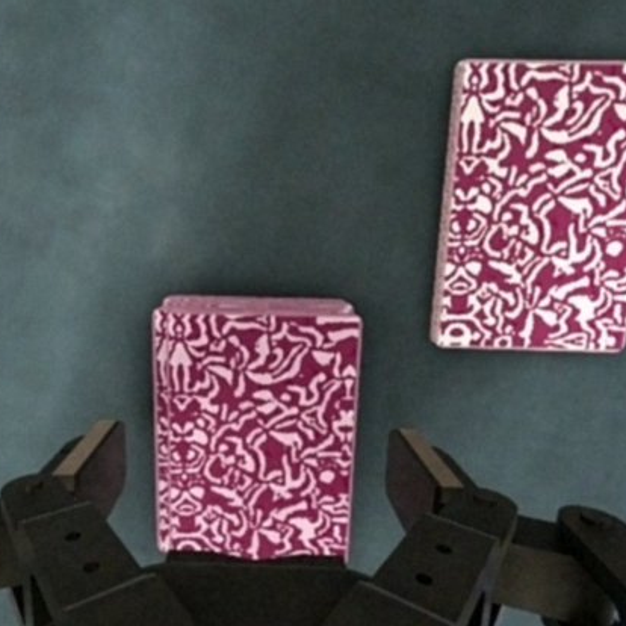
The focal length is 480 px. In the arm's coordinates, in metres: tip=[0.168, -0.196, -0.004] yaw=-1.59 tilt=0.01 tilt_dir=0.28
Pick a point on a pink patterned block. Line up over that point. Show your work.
Pink patterned block: at (549, 177)
Going straight down, the gripper lands at: (255, 435)
Gap right in the image ≈ 0.090 m
Gap up in the image ≈ 0.086 m
Image right, in the arm's axes = (cos(yaw), sin(yaw)) = (cos(-1.59), sin(-1.59)) = (-0.019, -1.000)
Image up, in the arm's axes = (-sin(yaw), cos(yaw)) = (1.000, -0.019)
Move = gap right × image right + gap up × image up = 0.090 × (-0.019, -1.000) + 0.086 × (1.000, -0.019) = (0.084, -0.092) m
Target = tip + move = (0.168, -0.196) + (0.084, -0.092) = (0.252, -0.288) m
Length of the move = √(0.084² + (-0.092)²) = 0.125 m
Lined up before the move (within 0.02 m)? 0.125 ≥ 0.02, so no
